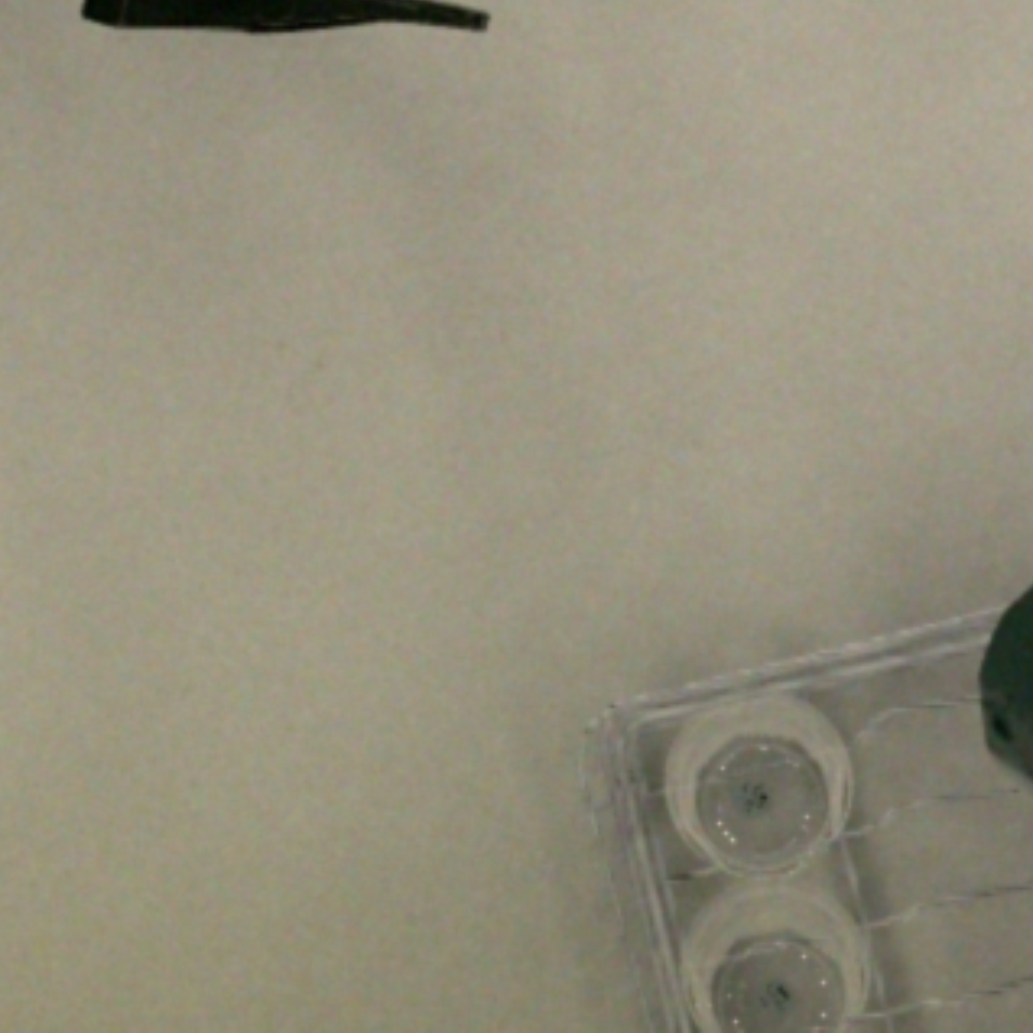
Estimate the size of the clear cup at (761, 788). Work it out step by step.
Real size ≈ 6.1 cm
Edge pixels: (669, 809), (850, 769)
Apparent size = √((850 - 669)² + (809 - 769)²) = 185 px
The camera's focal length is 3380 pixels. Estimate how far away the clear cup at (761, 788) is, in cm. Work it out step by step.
Depth = focal length × real size / apparent size = 3380 × 6.1 / 185 = 111.4 cm
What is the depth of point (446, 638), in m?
1.187
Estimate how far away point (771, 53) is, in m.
1.194
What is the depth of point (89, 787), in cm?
119.1
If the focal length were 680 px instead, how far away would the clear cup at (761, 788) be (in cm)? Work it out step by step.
Depth = focal length × real size / apparent size = 680 × 6.1 / 185 = 22.4 cm
